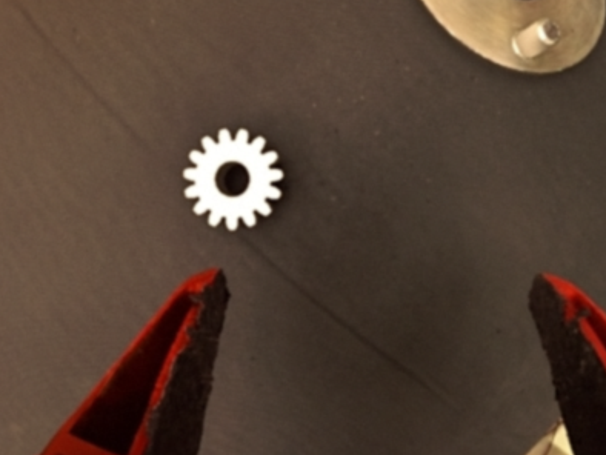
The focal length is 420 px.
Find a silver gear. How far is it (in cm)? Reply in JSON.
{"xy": [208, 192], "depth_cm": 17.1}
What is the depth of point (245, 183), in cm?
19.8
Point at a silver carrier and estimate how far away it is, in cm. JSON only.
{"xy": [579, 2], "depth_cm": 20.9}
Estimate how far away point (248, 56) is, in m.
0.198
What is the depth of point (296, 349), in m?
0.200
